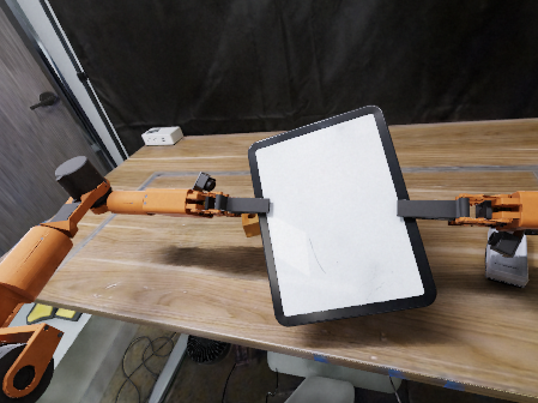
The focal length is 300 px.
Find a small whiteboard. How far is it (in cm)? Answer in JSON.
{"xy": [355, 262], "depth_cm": 39.7}
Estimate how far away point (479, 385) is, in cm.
36.3
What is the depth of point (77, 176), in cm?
48.8
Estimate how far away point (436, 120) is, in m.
0.906
